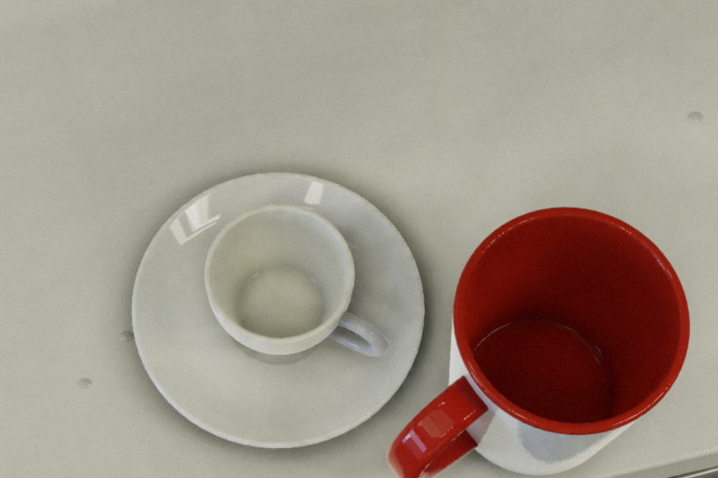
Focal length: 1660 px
[INFO] the white red mug at pixel <537, 285> depth estimate (centimetres): 72.3
[INFO] the small white espresso cup at pixel <256, 291> ↔ the white red mug at pixel <537, 285> distance (centimetres): 12.6
[INFO] the white red mug at pixel <537, 285> width, estimated (centimetres): 8.2
[INFO] width of the small white espresso cup at pixel <256, 291> (centimetres): 6.1
